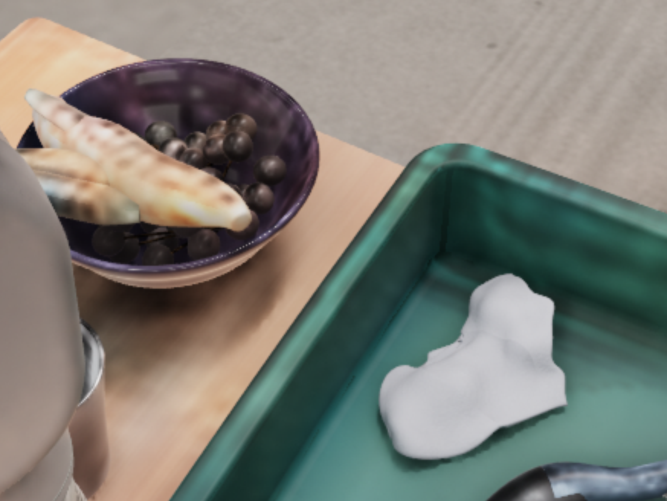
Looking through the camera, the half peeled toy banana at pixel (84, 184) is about 813 millimeters away.
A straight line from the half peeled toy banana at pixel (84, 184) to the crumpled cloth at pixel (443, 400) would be 212 millimeters long.
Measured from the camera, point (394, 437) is 790 millimeters away.
